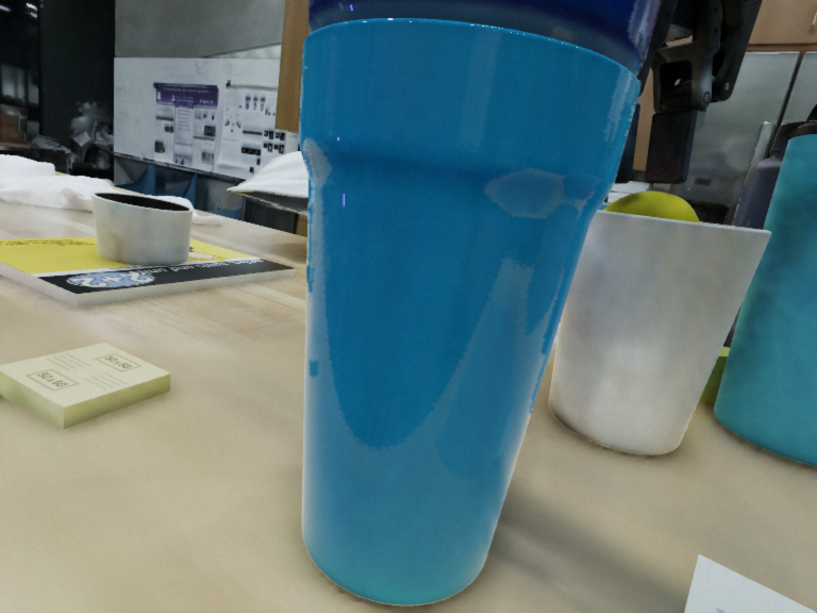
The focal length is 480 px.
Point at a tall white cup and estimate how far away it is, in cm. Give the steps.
Position in the image: (636, 316)
Edge pixels: (611, 449), (682, 221)
Size in pixels = √((682 - 611)² + (449 - 221)²) = 239 px
Real size ≈ 11.6 cm
Distance = focal length × real size / size in pixels = 480 × 11.6 / 239 = 23.3 cm
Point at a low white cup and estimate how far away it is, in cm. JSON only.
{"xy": [144, 220], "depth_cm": 42.3}
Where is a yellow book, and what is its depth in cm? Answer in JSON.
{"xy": [98, 283], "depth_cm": 36.7}
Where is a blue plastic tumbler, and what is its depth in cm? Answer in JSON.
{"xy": [421, 243], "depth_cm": 10.4}
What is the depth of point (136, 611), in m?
0.126
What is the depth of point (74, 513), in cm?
15.5
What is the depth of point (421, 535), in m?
0.129
